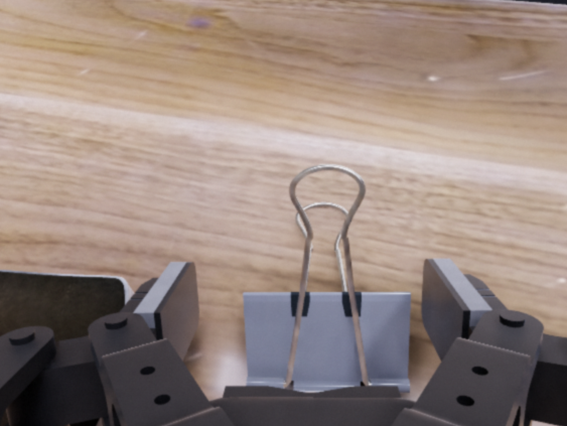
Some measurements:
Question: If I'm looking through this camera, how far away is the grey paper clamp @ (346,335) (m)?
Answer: 0.151 m

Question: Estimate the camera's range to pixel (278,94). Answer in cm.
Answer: 23.0 cm

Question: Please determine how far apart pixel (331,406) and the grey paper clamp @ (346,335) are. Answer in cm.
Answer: 7.1 cm

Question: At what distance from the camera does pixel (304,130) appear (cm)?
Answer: 21.8 cm

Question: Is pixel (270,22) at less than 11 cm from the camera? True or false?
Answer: false

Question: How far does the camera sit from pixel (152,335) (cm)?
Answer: 10.4 cm

